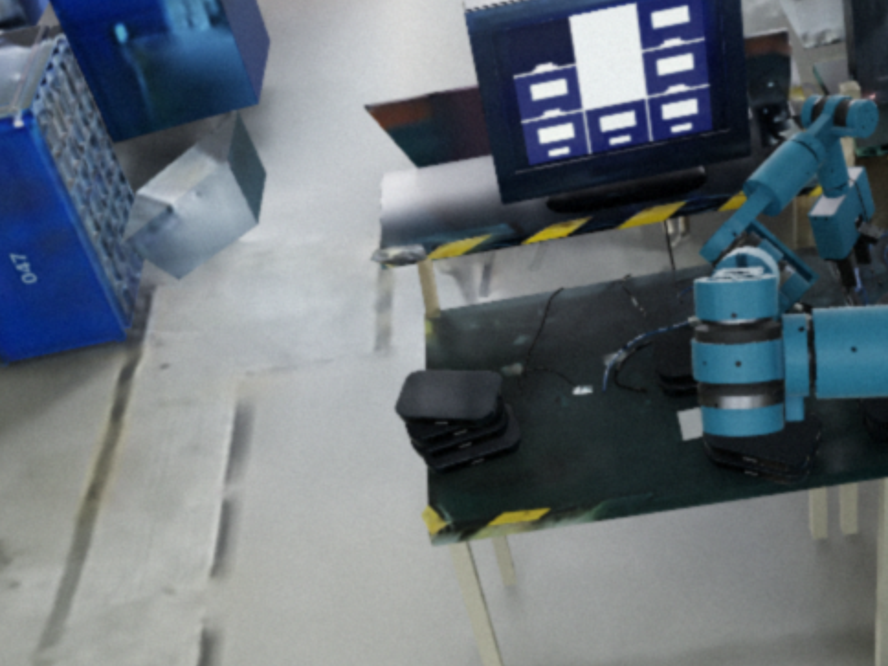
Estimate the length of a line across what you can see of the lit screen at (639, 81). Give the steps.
Actual span: about 45.7 cm
Opposite edges: (484, 113), (744, 61)
Span in pixels = sqrt((744 - 484)^2 + (113 - 61)^2) = 265 px
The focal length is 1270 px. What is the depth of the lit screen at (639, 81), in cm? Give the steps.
Depth = focal length * actual span / span in pixels = 1270 * 45.7 / 265 = 219.0 cm
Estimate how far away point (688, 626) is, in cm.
266.5
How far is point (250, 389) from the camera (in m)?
3.56
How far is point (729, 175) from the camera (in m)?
2.31
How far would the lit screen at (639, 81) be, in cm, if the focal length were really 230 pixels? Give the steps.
Depth = focal length * actual span / span in pixels = 230 * 45.7 / 265 = 39.7 cm
